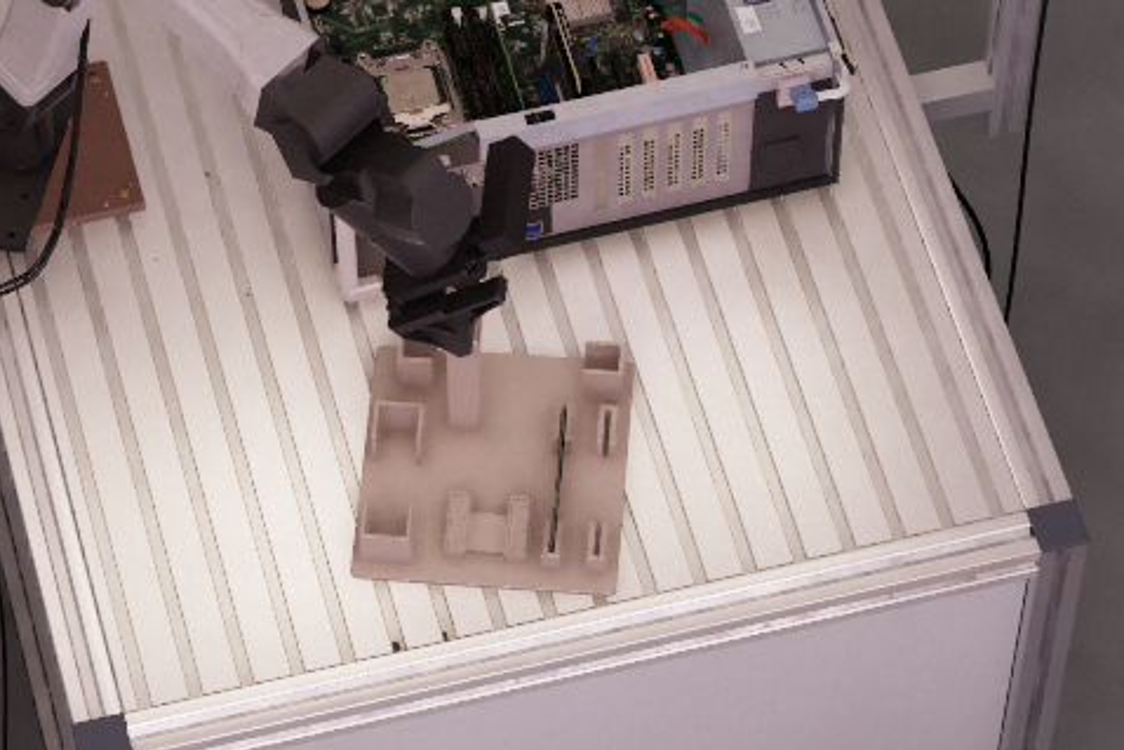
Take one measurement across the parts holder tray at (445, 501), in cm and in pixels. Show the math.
Actual span: about 20.8 cm
Opposite edges: (364, 444), (627, 465)
Apparent span = sqrt((627 - 364)^2 + (465 - 444)^2) = 264 px
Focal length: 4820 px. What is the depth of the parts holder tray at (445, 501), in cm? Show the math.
Depth = focal length * actual span / apparent span = 4820 * 20.8 / 264 = 379.8 cm
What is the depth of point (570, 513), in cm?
376.4
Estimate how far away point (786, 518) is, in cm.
377.3
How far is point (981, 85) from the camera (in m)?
4.027
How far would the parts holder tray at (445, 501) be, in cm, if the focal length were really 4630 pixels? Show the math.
Depth = focal length * actual span / apparent span = 4630 * 20.8 / 264 = 364.8 cm
